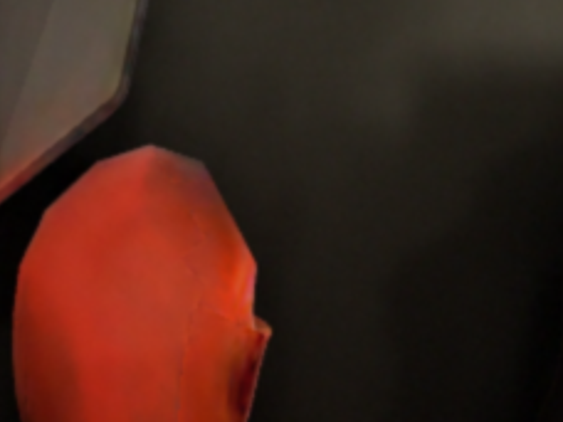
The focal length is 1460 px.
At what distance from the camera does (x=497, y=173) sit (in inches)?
5.23

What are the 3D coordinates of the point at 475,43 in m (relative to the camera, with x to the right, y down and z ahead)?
(0.017, -0.015, 0.131)

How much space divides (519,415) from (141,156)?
1.76 inches

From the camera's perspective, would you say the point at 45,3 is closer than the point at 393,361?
Yes

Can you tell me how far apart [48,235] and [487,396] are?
4.5 centimetres

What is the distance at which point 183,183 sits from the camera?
11.6cm

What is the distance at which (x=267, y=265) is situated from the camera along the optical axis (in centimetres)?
13.2

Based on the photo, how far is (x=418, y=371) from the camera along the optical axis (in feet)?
0.442

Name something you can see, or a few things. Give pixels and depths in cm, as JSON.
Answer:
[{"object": "orange handled pliers", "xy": [60, 8], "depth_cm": 11.3}]

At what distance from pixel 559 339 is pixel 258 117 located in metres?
0.034

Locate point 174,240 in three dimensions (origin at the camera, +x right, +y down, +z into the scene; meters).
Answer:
(-0.008, 0.002, 0.114)

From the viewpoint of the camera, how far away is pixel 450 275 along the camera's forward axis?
13.4cm

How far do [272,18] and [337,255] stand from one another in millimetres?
22

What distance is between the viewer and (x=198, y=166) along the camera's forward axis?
118 mm

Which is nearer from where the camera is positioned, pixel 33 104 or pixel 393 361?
pixel 33 104

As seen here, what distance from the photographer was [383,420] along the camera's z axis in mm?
135

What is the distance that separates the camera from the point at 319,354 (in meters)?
0.134

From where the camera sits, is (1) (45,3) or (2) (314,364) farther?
(2) (314,364)
